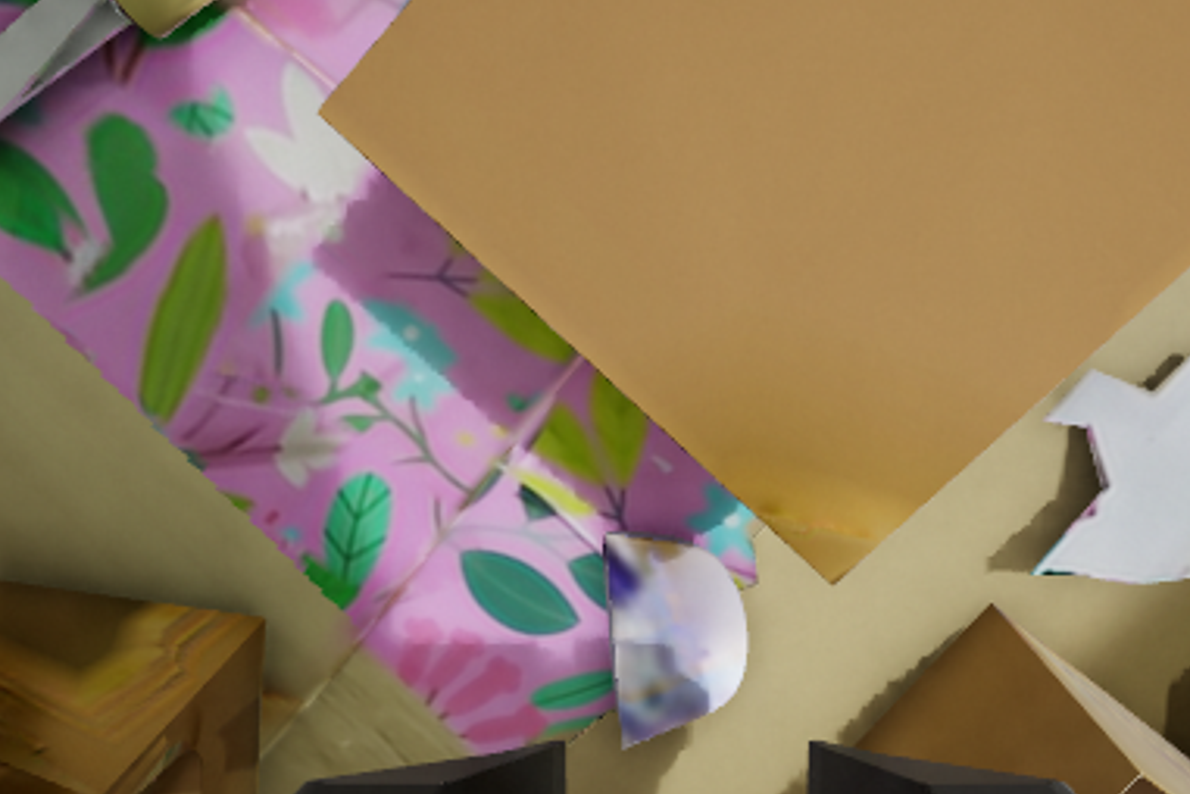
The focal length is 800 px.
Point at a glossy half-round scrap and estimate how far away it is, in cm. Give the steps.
Position in the image: (654, 639)
Endpoints: (669, 534), (685, 724)
Apparent size = sqrt((685 - 669)^2 + (724 - 534)^2) = 191 px
Real size: about 5.4 cm
Depth = focal length * real size / apparent size = 800 * 5.4 / 191 = 22.6 cm
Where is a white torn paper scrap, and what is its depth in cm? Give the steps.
Position in the image: (1154, 529)
Endpoints: (1165, 581), (1182, 363)
Apparent size = sqrt((1182 - 1165)^2 + (581 - 363)^2) = 219 px
Real size: about 5.4 cm
Depth = focal length * real size / apparent size = 800 * 5.4 / 219 = 19.7 cm
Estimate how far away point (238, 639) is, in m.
0.20
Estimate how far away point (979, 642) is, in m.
0.21
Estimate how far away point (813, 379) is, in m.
0.13
